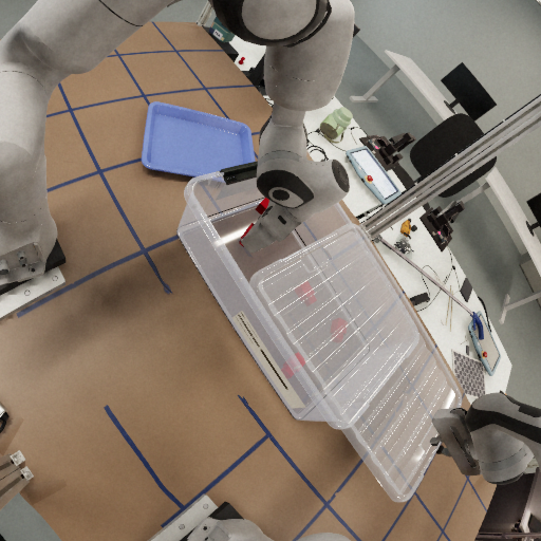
Q: Estimate the camera's range to the long thin bar @ [480, 325]. Answer in cm. Just the number.
A: 141.1
Q: From the camera's point of view, which is nearer: the green flask @ [341, 116] or the clear plastic box lid @ [376, 325]?
A: clear plastic box lid
Q: What's the camera depth reading for the teach pendant @ [367, 169]? Answer in cm. Just the number.
A: 145.3
Q: What's the camera-distance offset of the surface at [461, 116] beyond the blue tray @ [172, 137]? Answer in cm. Just the number.
A: 98.6
Q: Please identify which of the surface at [95, 82] and the surface at [478, 390] is nearest the camera.
A: surface at [95, 82]
Q: The surface at [181, 436] or the surface at [392, 191]: which one is farther away from the camera?
A: surface at [392, 191]
